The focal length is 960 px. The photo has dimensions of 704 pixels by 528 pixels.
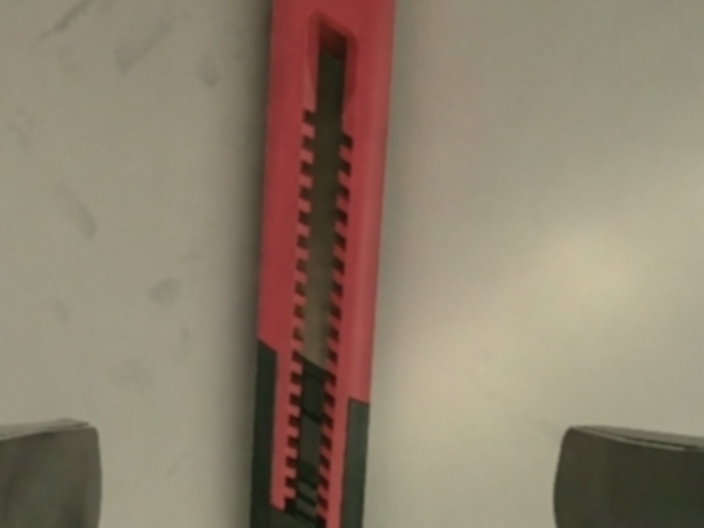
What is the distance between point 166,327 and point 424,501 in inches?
2.85

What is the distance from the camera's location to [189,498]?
0.223m

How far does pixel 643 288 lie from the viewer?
0.680 ft

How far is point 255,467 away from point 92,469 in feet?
0.323

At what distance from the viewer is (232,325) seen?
8.13 inches

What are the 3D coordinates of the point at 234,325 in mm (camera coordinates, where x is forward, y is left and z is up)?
(207, 25, -13)

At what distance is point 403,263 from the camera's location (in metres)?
0.203

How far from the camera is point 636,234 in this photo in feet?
0.664

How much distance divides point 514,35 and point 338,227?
0.050 metres

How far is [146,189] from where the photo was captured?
19.4 centimetres

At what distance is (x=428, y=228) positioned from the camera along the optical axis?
7.86 inches

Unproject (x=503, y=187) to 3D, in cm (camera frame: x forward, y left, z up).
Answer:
(19.7, -3.1, 1.6)

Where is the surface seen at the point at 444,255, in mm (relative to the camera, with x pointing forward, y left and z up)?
(202, -19, 2)

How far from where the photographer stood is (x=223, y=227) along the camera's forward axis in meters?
0.198

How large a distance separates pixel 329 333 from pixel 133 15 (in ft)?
0.243

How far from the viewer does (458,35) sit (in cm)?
18.4
